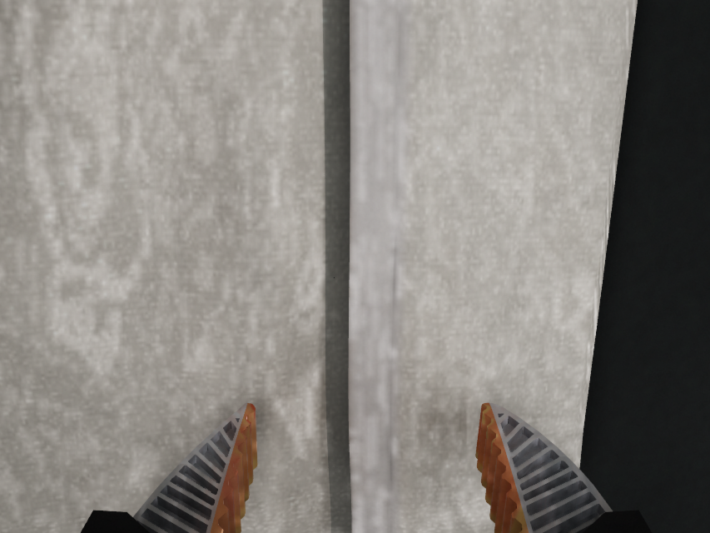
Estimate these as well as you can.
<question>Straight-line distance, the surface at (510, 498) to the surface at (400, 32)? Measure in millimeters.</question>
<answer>Around 91 millimeters.</answer>
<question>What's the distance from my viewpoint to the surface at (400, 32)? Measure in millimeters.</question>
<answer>Around 142 millimeters.</answer>
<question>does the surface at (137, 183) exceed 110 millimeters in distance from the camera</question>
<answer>Yep.</answer>
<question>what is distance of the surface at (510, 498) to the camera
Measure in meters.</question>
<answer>Around 0.135 meters.</answer>
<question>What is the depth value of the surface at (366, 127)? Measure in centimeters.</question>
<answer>Around 14.6 centimeters.</answer>
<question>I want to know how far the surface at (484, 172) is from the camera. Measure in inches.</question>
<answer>Around 6.1 inches.</answer>
